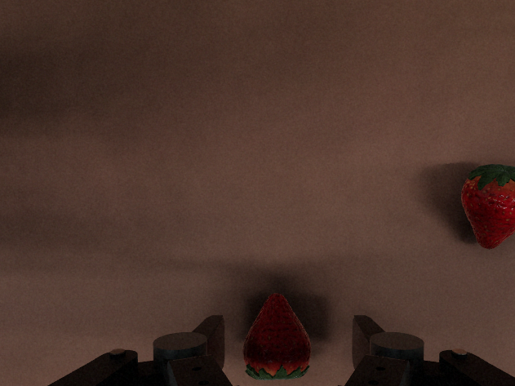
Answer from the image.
The estimated depth of the strawberry at column 277, row 357 from the camera is sixteen centimetres.
Measured across, the strawberry at column 277, row 357 comes to three centimetres.
